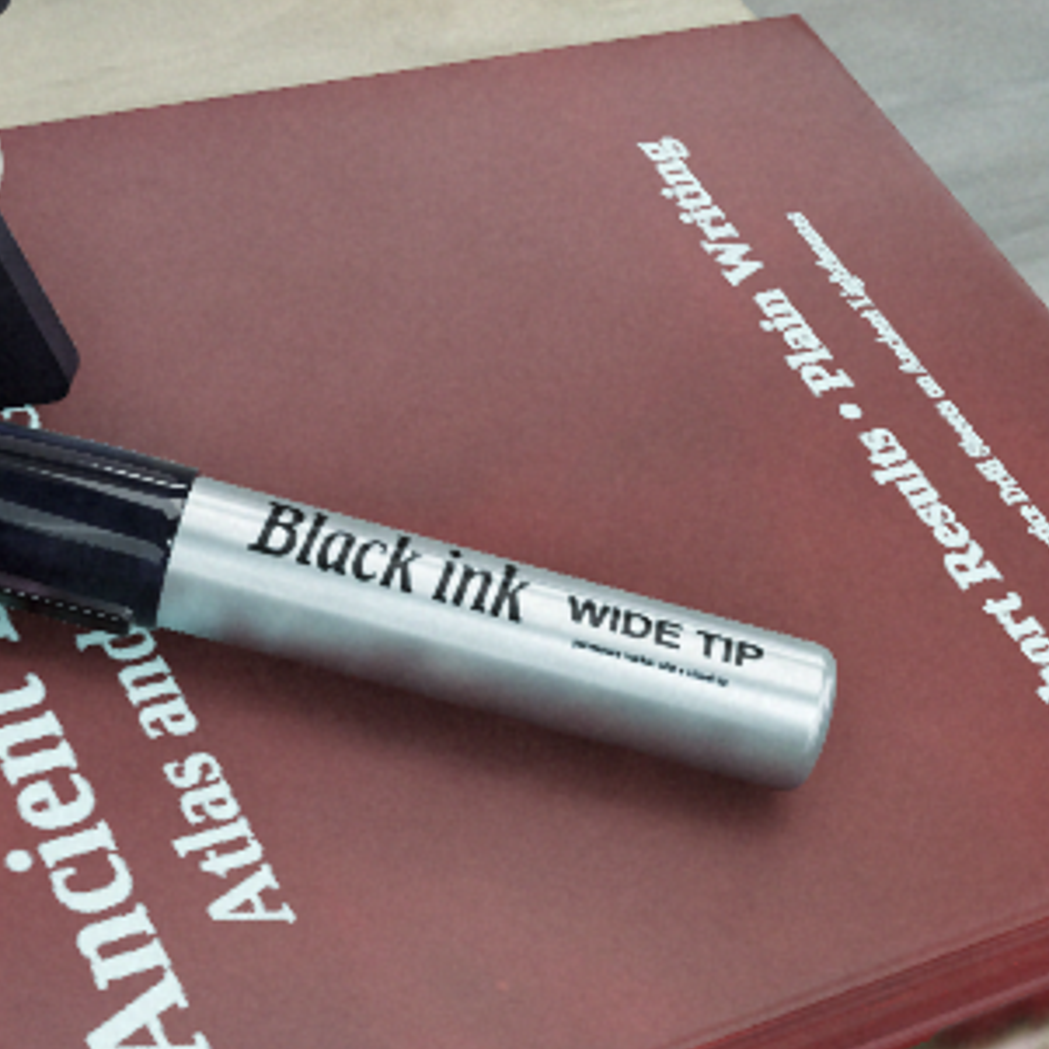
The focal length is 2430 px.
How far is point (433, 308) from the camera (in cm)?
38.2
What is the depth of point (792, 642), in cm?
32.4
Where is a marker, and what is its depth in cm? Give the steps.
Position in the image: (311, 597)
Edge pixels: (174, 549), (828, 724)
Span in the image = √((828 − 174)² + (724 − 549)²) = 677 px
Real span ≈ 8.8 cm
Depth = focal length × real span / span in the image = 2430 × 8.8 / 677 = 31.6 cm
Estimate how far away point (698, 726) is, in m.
0.318
